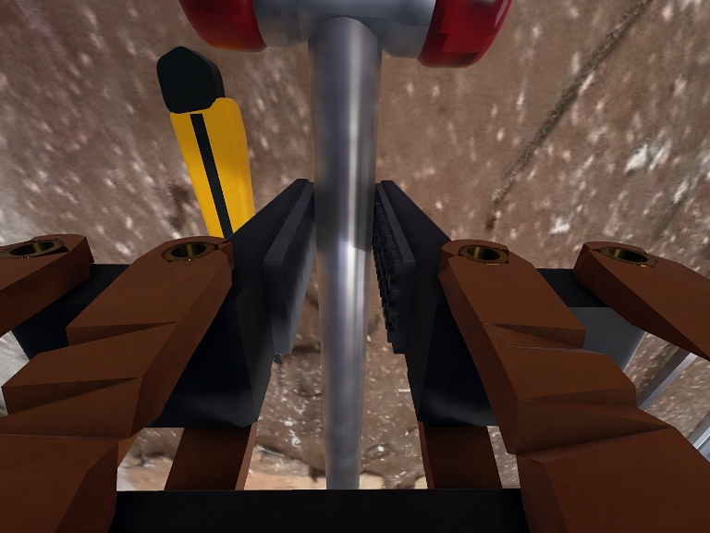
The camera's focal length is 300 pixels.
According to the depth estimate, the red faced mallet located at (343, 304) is 10.4cm from the camera.
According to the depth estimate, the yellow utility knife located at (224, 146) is 12.2cm from the camera.
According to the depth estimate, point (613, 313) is 3.7cm from the camera.
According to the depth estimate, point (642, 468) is 1.5cm from the camera.
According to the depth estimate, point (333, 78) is 7.3cm from the camera.
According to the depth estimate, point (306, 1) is 6.4cm from the camera.
